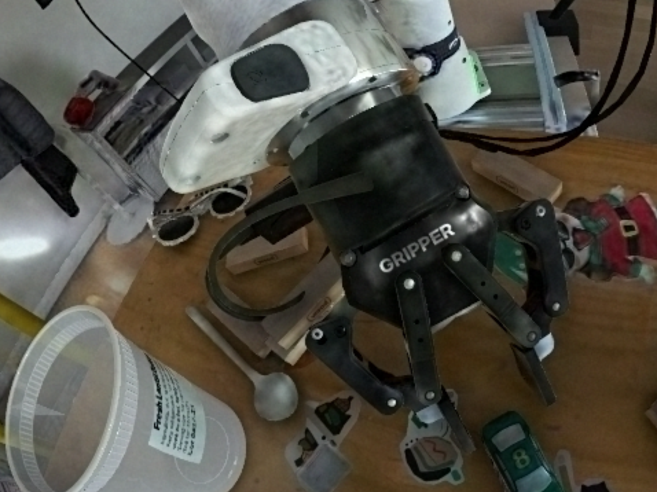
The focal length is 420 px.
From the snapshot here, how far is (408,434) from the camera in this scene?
9.60 inches

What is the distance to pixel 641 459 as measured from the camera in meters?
0.174

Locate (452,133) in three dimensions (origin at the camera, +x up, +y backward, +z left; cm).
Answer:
(8.3, -29.3, -9.1)

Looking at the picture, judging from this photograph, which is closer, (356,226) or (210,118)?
(210,118)

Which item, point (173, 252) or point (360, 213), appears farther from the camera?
point (173, 252)

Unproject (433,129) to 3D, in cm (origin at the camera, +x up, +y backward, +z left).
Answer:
(5.4, -18.6, -4.8)

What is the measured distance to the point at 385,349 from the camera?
28.3 centimetres

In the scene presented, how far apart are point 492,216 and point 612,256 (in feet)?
0.450

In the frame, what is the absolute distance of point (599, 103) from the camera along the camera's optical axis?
0.226 metres

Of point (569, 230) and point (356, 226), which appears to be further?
point (569, 230)

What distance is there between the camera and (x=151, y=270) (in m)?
0.432

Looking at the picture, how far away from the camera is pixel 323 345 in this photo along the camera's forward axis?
194 millimetres

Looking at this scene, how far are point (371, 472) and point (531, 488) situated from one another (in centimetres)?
10.3

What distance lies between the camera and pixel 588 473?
185 millimetres

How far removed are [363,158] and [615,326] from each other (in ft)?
0.656

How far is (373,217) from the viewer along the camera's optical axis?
0.558 feet

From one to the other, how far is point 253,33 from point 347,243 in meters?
0.102
